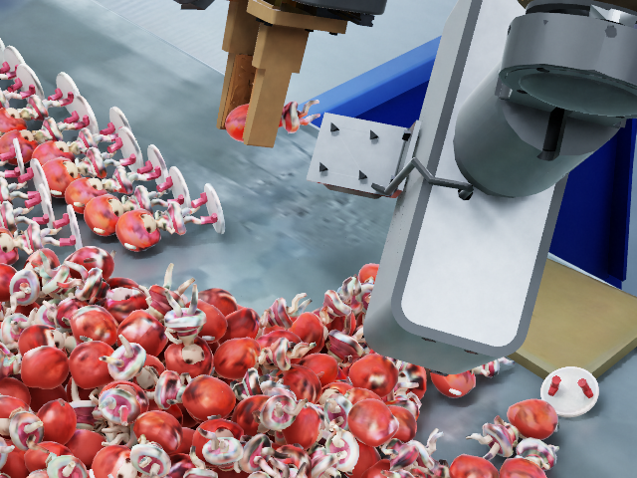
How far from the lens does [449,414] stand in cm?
111.8

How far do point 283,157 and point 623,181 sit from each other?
71.3 centimetres

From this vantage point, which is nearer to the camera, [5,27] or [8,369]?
[8,369]

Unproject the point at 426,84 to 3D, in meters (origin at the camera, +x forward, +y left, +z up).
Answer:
(1.754, -0.074, 0.106)

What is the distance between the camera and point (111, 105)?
4.411 feet

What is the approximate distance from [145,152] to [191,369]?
0.259 m

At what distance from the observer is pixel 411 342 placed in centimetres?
89.4

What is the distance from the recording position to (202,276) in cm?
121.0

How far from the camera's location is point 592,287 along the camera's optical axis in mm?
1186

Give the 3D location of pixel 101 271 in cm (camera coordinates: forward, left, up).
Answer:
(109.9, 9.4, -1.4)

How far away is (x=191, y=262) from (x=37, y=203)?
0.274ft

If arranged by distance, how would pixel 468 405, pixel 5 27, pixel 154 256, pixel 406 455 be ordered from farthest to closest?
pixel 5 27 > pixel 154 256 > pixel 468 405 > pixel 406 455

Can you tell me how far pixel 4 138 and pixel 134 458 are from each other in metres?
0.311

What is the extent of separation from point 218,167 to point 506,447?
274mm

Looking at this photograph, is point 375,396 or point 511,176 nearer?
point 511,176

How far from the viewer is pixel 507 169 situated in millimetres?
825

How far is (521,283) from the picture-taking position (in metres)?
0.879

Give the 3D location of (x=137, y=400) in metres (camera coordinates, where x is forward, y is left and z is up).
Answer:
(1.035, 0.073, -0.066)

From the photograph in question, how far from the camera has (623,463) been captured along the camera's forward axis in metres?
1.087

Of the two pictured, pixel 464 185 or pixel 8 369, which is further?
pixel 8 369

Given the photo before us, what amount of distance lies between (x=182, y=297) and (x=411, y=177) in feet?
0.760

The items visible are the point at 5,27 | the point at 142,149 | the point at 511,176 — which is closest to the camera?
the point at 511,176

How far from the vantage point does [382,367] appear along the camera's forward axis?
1093 millimetres
